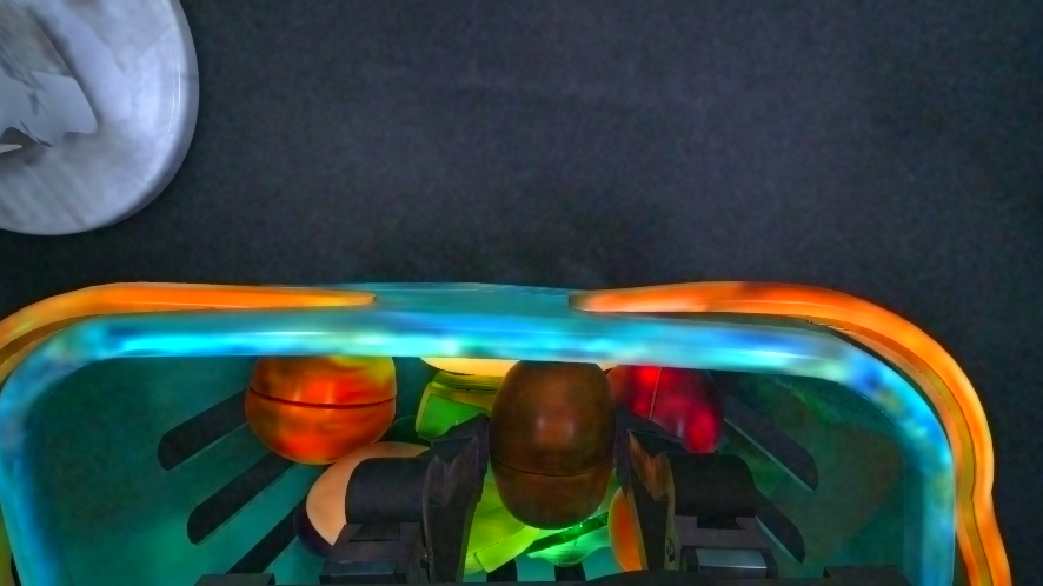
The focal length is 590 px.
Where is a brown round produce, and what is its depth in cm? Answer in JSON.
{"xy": [573, 464], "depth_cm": 19.0}
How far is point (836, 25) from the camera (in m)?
0.234
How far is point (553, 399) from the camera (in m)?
0.187
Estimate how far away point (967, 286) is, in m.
0.262
